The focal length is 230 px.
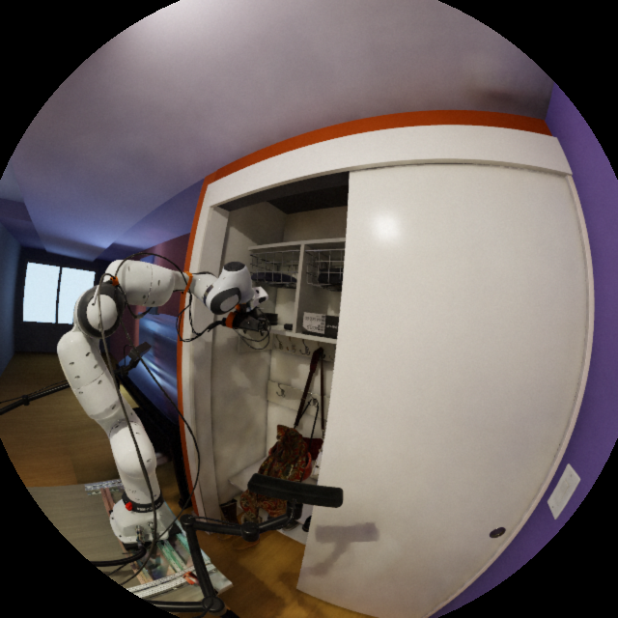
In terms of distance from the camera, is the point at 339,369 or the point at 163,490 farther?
the point at 163,490

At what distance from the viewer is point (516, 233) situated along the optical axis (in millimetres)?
373

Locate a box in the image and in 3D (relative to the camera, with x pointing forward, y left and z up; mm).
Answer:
[315,321], at (971, -26, -51)

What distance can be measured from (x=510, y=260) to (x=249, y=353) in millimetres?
1257

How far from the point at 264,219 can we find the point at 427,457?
1.358m

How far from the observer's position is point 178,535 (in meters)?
0.368

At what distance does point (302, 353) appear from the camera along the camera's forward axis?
1.304 metres

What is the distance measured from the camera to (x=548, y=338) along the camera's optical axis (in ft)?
1.053

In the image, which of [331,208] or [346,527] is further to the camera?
[331,208]

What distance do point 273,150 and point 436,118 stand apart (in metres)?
0.619

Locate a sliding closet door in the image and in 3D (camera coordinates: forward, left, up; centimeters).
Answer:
[460, 429], at (41.6, -36.1, -28.7)

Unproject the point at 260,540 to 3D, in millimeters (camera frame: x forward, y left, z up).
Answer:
(942, 320, -1516)

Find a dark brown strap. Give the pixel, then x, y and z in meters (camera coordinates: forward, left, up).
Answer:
(317, 357), at (1.232, -0.045, -0.265)

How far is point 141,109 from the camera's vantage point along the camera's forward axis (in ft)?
1.528

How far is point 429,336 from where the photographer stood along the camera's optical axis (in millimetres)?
481

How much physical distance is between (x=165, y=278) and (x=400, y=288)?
573 mm

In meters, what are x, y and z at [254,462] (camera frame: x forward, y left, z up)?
(1.325, 0.378, -1.060)

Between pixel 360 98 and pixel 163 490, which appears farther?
pixel 163 490

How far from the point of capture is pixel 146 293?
1.461 feet

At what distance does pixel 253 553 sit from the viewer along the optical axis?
81.2 cm
